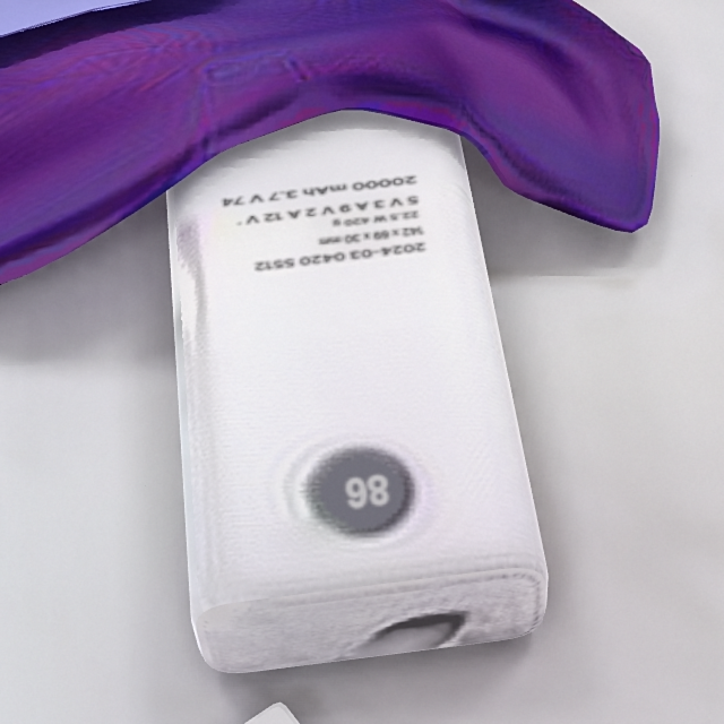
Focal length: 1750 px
The white power bank at <289, 286> appears at a camera distance of 15 inches.
The point at <354, 101> is at a depth of 16 inches.
In camera coordinates, the point at <281, 131> has a depth of 16 inches.
Taking depth into account, the white power bank at <289, 286> and the point at <194, 476> are 2 inches apart.
